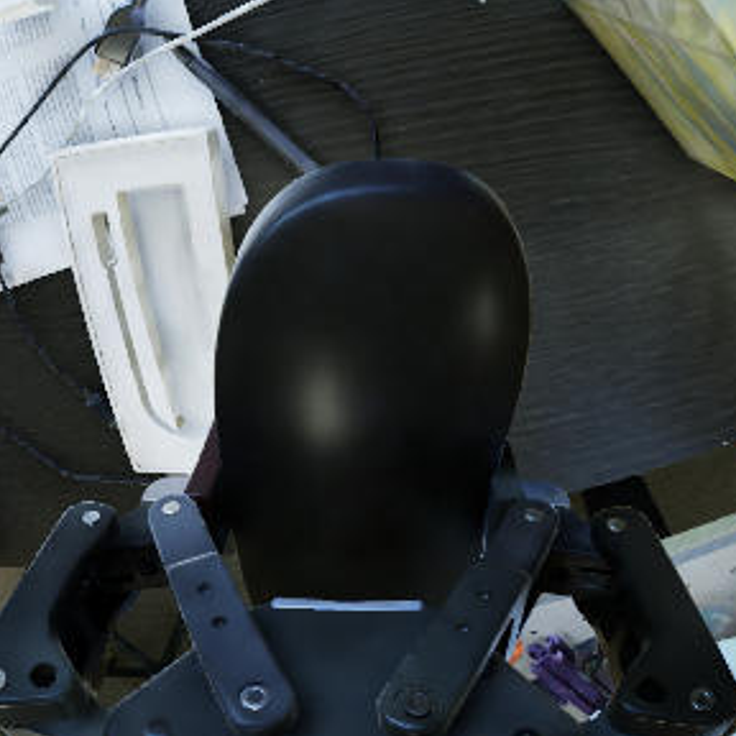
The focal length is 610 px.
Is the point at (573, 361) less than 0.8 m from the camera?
Yes

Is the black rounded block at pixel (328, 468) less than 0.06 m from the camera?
No

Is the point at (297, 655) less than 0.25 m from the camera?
Yes

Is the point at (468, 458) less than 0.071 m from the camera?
No

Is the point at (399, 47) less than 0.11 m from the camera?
No

